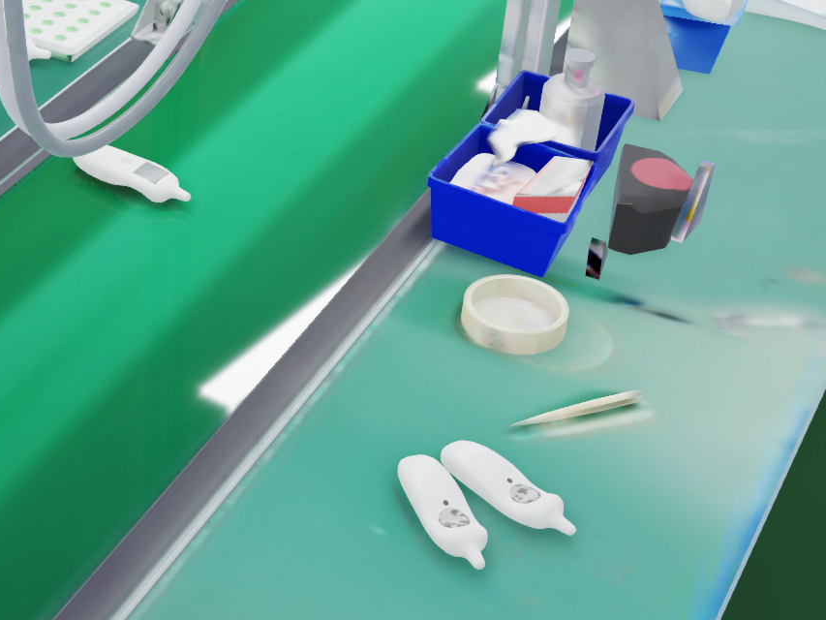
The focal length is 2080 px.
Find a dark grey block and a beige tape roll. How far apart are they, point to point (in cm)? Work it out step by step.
Dark grey block: at (652, 197), depth ≈ 175.8 cm
Beige tape roll: at (542, 316), depth ≈ 168.3 cm
Offset across the image ≈ 14.2 cm
Depth offset = 175.8 - 168.3 = 7.5 cm
Distance = √(offset across the image² + depth offset²) = √(14.2² + 7.5²) = 16.1 cm
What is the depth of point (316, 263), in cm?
173.5
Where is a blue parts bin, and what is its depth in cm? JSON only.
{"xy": [525, 249], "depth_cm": 172.0}
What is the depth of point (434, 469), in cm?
147.2
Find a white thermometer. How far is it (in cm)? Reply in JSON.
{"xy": [130, 175], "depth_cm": 178.3}
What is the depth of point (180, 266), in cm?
171.1
